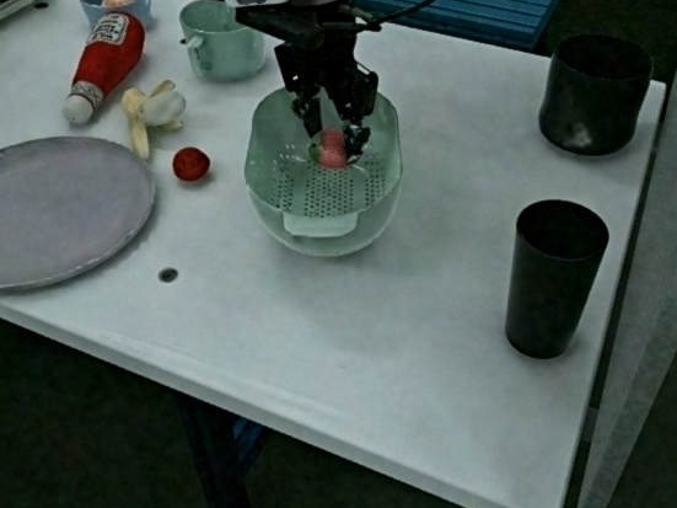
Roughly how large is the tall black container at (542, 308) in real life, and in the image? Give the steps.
Actual size ≈ 16.0 cm
Edge pixels: (522, 352), (572, 201)
Size in pixels = √((572 - 522)² + (352 - 201)²) = 159 px
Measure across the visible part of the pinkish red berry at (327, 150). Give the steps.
Actual size ≈ 5.0 cm
Edge pixels: (320, 131), (335, 169)
Size in pixels = √((335 - 320)² + (169 - 131)²) = 41 px
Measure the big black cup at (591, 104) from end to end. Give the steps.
Actual size ≈ 17.0 cm
Edge pixels: (579, 154), (609, 35)
Size in pixels = √((609 - 579)² + (154 - 35)²) = 123 px
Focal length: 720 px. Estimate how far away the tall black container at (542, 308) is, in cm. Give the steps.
Distance from the camera = focal length · actual size / size in pixels = 720 · 16.0 / 159 = 72.5 cm
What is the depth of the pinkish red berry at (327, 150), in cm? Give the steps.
Distance from the camera = focal length · actual size / size in pixels = 720 · 5.0 / 41 = 87.8 cm
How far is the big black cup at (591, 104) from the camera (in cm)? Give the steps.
Distance from the camera = focal length · actual size / size in pixels = 720 · 17.0 / 123 = 99.5 cm
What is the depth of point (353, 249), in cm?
79.9
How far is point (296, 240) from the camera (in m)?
0.771
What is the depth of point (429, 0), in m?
0.713
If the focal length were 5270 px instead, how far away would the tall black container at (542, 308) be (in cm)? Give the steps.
Distance from the camera = focal length · actual size / size in pixels = 5270 · 16.0 / 159 = 530.3 cm
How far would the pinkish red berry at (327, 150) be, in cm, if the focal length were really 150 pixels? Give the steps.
Distance from the camera = focal length · actual size / size in pixels = 150 · 5.0 / 41 = 18.3 cm
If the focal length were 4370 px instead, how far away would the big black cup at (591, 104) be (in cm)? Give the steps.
Distance from the camera = focal length · actual size / size in pixels = 4370 · 17.0 / 123 = 604.0 cm
